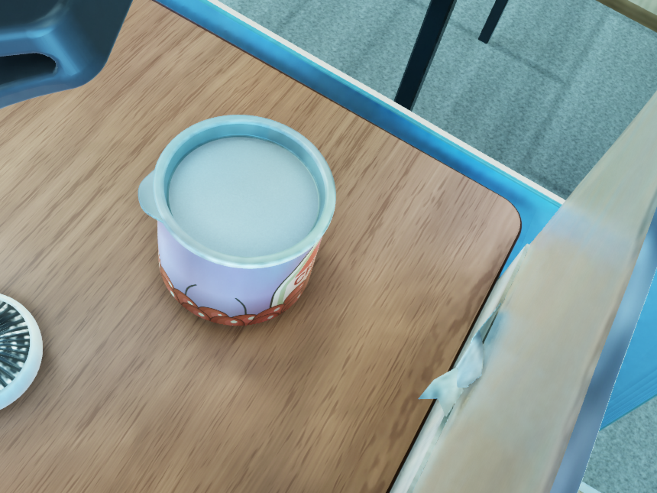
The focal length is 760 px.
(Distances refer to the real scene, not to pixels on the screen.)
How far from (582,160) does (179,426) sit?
119.1cm

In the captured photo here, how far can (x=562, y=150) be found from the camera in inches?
52.82

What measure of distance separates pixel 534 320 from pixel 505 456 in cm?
6.3

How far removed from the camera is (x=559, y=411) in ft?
0.446

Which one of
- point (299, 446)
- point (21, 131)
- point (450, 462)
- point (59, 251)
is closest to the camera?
point (450, 462)

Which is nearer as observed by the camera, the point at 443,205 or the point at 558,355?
the point at 558,355

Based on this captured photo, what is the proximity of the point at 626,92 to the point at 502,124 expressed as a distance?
0.289 meters

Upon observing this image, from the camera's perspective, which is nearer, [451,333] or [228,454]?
[228,454]

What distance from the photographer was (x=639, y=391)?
437 mm

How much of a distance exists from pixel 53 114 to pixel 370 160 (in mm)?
145

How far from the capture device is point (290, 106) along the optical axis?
369mm

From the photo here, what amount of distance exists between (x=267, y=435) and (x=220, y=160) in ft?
0.346

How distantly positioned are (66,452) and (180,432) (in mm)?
40

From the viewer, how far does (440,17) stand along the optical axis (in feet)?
2.297

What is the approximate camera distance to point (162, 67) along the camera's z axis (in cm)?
36.7

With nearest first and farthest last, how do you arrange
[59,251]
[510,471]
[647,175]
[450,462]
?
[510,471] < [647,175] < [450,462] < [59,251]

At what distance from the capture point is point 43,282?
302mm

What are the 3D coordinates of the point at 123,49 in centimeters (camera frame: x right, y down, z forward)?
(-9.9, -9.5, 36.9)

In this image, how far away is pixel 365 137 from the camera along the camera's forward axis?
367mm

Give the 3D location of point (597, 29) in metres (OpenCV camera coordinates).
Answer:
(0.543, -0.438, 1.524)

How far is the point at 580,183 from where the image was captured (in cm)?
27.5

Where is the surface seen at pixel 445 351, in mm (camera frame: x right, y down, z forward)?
(49, 44, 317)

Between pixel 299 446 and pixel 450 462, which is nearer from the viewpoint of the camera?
pixel 450 462
